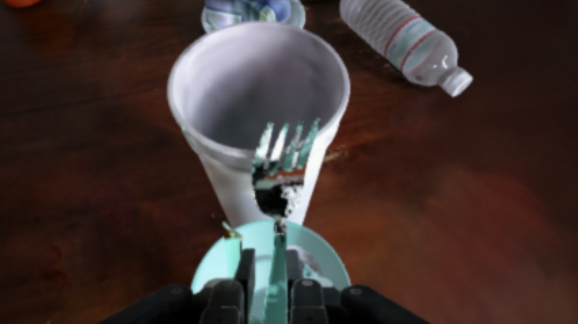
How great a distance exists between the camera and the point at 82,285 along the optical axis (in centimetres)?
31.1

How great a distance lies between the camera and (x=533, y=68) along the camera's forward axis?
1.545 feet

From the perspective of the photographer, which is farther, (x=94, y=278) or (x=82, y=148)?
(x=82, y=148)

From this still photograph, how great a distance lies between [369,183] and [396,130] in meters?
0.081

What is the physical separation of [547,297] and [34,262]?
476mm

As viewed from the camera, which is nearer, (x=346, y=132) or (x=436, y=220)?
(x=436, y=220)

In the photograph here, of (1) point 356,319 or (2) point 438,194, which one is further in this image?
(2) point 438,194

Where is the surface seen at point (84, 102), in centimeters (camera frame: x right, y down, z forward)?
(-25.0, -7.3, 41.9)

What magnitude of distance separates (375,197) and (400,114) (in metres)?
0.120

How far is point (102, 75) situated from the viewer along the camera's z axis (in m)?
0.442

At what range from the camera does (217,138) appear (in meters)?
0.251

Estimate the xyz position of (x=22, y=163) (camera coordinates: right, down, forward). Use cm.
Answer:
(-29.2, 0.2, 37.3)

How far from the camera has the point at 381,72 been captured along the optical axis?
0.459 meters

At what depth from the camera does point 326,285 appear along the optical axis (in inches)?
5.73

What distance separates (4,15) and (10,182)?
11.56 inches

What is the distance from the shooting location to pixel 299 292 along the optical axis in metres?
0.131

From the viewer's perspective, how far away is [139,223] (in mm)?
343

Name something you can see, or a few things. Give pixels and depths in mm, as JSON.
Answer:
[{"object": "fork", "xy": [272, 195], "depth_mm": 169}, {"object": "clear water bottle", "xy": [437, 63], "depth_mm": 401}]
